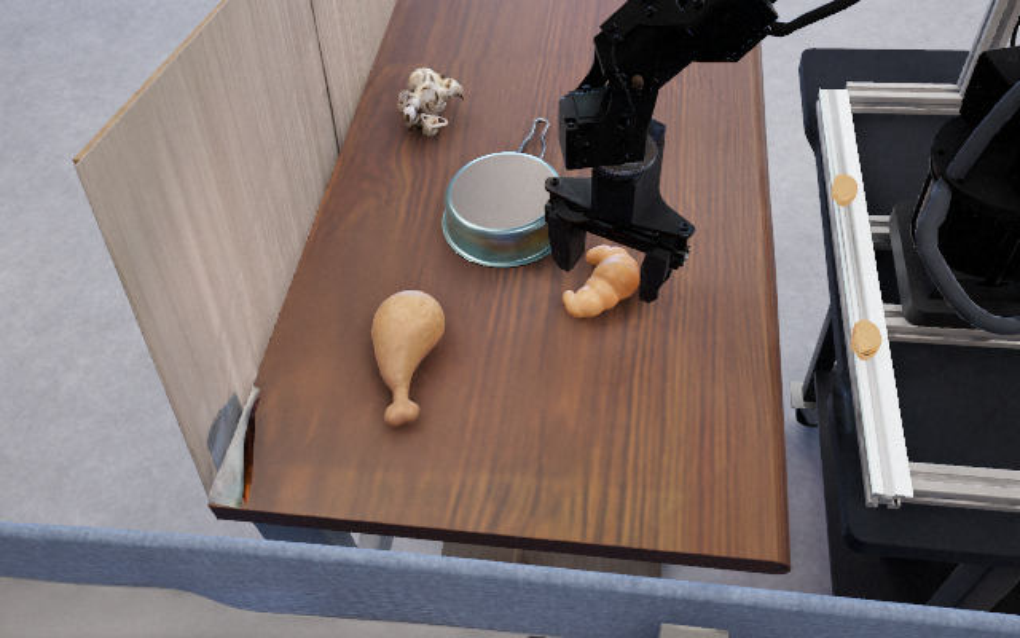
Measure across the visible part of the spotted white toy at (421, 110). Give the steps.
True span: about 5.6 cm
Endpoints: (408, 130), (445, 75)
Apparent span = sqrt((445 - 408)^2 + (130 - 75)^2) = 66 px
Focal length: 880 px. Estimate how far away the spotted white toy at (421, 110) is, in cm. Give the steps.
Depth = focal length * true span / apparent span = 880 * 5.6 / 66 = 74.7 cm
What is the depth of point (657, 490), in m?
0.52
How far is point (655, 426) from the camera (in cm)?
55.0
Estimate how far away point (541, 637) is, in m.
0.46
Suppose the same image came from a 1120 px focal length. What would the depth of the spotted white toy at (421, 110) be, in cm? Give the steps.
Depth = focal length * true span / apparent span = 1120 * 5.6 / 66 = 95.0 cm
